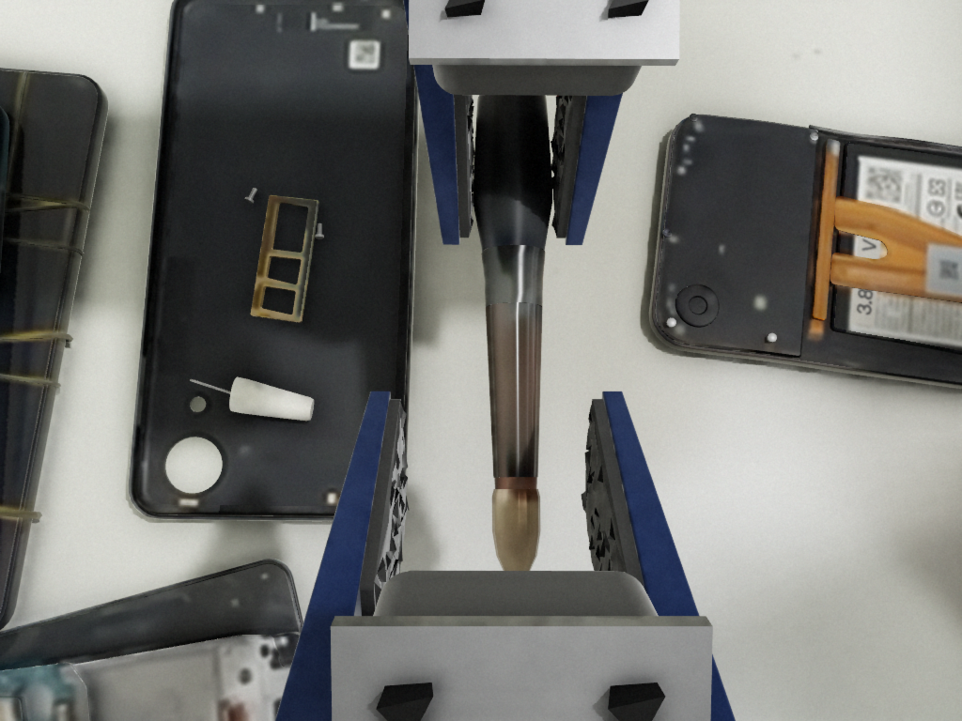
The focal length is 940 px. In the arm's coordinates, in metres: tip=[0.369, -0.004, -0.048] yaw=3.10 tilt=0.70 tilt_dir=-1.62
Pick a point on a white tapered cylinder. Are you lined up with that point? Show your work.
White tapered cylinder: at (268, 399)
Spot straight below the gripper: (494, 458)
Error right in the picture: about -0.063 m
Error up in the picture: about 0.022 m
Picture right, in the arm's axes = (cos(yaw), sin(yaw)) = (cos(3.10), sin(3.10)) = (-0.999, 0.042)
Picture up, in the arm's axes = (-sin(yaw), cos(yaw)) = (-0.042, -0.999)
Move = error right * picture right + error up * picture up = -0.063 * (-0.999, 0.042) + 0.022 * (-0.042, -0.999) = (0.062, -0.025) m
New position = tip + move = (0.369, -0.004) + (0.062, -0.025) = (0.431, -0.029) m
Length of the move = sqrt(0.062^2 + (-0.025)^2) = 0.067 m
Lined up (within 0.02 m)? 0.067 >= 0.02, so no
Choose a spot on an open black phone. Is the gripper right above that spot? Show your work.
Open black phone: at (745, 272)
Spot straight below the gripper: (494, 458)
Error right in the picture: about 0.075 m
Error up in the picture: about 0.059 m
Picture right, in the arm's axes = (cos(yaw), sin(yaw)) = (cos(3.10), sin(3.10)) = (-0.999, 0.042)
Picture up, in the arm's axes = (-sin(yaw), cos(yaw)) = (-0.042, -0.999)
Move = error right * picture right + error up * picture up = 0.075 * (-0.999, 0.042) + 0.059 * (-0.042, -0.999) = (-0.077, -0.056) m
New position = tip + move = (0.369, -0.004) + (-0.077, -0.056) = (0.292, -0.060) m
Length of the move = sqrt((-0.077)^2 + (-0.056)^2) = 0.095 m
Lined up (within 0.02 m)? 0.095 >= 0.02, so no
